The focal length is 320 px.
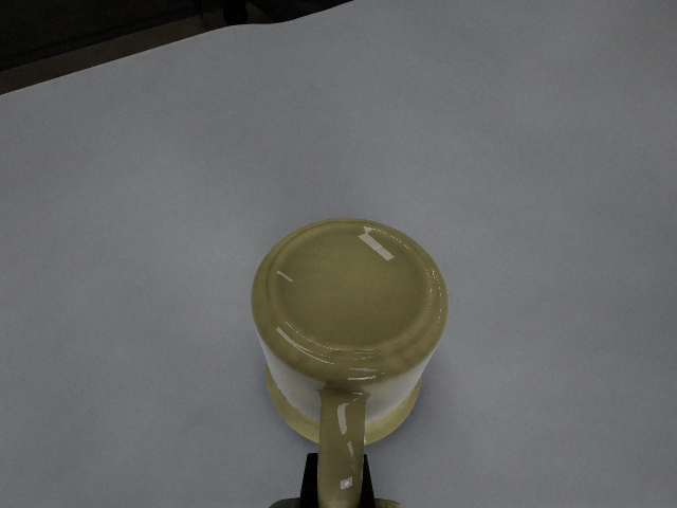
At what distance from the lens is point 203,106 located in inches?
12.68

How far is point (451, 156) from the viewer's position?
0.304 metres

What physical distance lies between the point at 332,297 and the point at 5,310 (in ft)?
0.798

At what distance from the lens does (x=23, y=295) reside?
0.736ft

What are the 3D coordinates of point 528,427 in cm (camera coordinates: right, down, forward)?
(11.8, 10.8, 19.9)

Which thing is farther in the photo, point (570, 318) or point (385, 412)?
point (570, 318)

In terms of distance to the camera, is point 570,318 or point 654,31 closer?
point 570,318

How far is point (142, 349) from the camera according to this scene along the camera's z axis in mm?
211

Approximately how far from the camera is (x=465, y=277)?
24.5cm

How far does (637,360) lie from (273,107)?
0.368 metres

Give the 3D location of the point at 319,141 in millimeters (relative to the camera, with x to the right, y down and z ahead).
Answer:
(-18, -108, 306)

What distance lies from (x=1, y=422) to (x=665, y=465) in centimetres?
39.7

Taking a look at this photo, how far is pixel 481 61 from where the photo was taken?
378 mm

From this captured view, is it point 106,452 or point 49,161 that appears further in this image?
point 49,161

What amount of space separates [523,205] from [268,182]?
225 mm

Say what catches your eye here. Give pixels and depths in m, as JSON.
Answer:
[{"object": "cup", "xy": [358, 295], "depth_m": 0.132}]

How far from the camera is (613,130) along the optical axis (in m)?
0.331

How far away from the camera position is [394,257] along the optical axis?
0.147 metres
